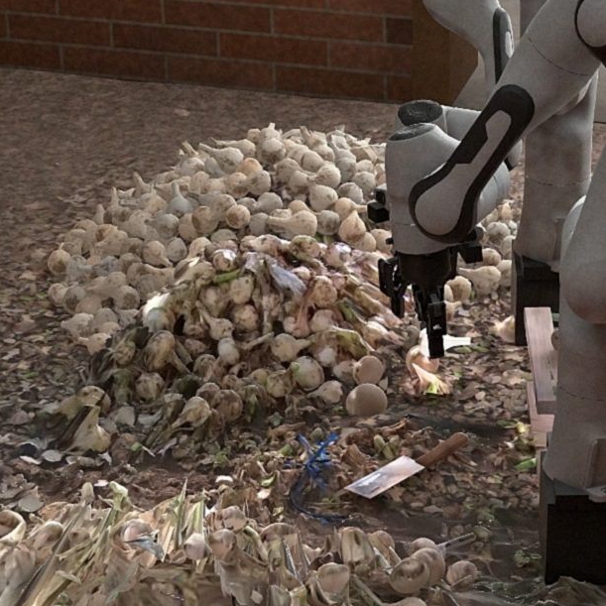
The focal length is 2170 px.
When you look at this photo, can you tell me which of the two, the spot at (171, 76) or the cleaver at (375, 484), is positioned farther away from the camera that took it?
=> The spot at (171, 76)
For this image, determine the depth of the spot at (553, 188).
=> Approximately 359 cm
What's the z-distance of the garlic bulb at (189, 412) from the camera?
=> Approximately 344 cm
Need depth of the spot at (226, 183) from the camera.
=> Approximately 382 cm
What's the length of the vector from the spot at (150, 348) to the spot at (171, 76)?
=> Approximately 138 cm
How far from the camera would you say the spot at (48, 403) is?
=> Approximately 353 cm
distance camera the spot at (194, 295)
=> Approximately 358 cm
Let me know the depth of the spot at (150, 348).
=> Approximately 353 cm
